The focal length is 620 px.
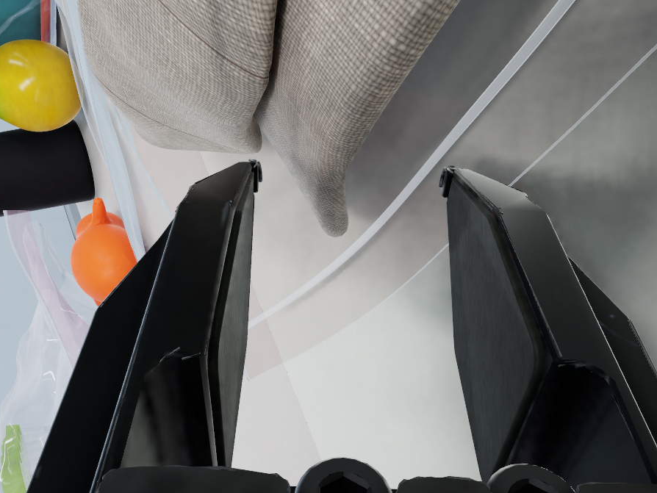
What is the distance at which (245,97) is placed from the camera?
0.104 meters

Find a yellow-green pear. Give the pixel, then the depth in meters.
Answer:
(41, 76), 0.421 meters

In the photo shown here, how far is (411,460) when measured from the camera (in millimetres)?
171

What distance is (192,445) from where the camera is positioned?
0.068 meters

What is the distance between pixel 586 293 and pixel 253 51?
55 mm

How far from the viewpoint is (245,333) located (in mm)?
93

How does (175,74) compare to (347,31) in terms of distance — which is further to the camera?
(175,74)

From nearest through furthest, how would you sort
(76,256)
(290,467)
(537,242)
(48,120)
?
(537,242), (290,467), (76,256), (48,120)

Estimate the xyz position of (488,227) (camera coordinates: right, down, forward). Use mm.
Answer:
(20, -2, 79)

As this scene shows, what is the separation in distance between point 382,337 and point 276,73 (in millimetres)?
91

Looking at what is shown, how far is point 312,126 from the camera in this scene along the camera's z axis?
93mm

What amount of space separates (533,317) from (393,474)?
5.16 inches

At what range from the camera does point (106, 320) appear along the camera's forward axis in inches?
2.73

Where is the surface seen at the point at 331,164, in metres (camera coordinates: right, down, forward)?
(0.000, -0.013, 0.096)

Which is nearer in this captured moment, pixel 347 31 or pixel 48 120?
pixel 347 31

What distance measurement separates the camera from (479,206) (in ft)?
0.277

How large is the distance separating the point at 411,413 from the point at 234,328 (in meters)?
0.099

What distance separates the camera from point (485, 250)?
82 millimetres
